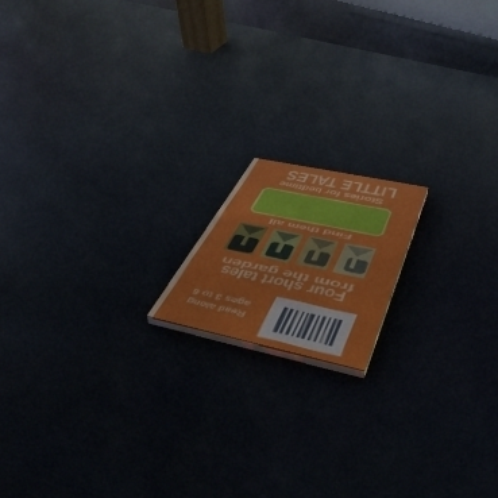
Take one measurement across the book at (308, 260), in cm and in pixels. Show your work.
Real span ≈ 13.8 cm
Opposite edges: (202, 233), (396, 283)
Apparent span = √((396 - 202)² + (283 - 233)²) = 200 px
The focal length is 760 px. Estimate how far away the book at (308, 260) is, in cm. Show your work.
Depth = focal length × real span / apparent span = 760 × 13.8 / 200 = 52.4 cm
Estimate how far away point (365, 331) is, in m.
0.45
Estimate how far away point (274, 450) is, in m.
0.40
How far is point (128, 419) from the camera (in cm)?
41.9
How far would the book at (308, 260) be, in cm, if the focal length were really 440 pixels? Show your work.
Depth = focal length × real span / apparent span = 440 × 13.8 / 200 = 30.4 cm
